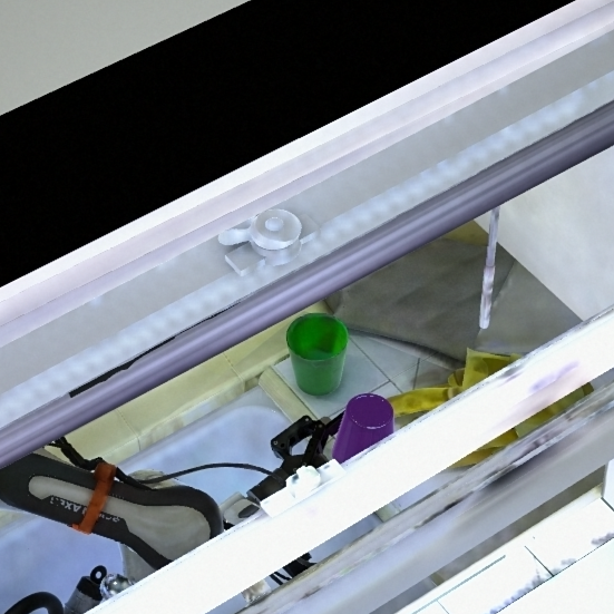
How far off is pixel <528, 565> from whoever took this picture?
Roughly 1.80 m.
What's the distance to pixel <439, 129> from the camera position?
Roughly 1.21 m.
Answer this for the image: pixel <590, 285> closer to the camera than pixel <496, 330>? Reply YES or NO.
YES.
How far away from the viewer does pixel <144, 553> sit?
Roughly 1.98 m.
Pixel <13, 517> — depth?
Roughly 2.20 m.
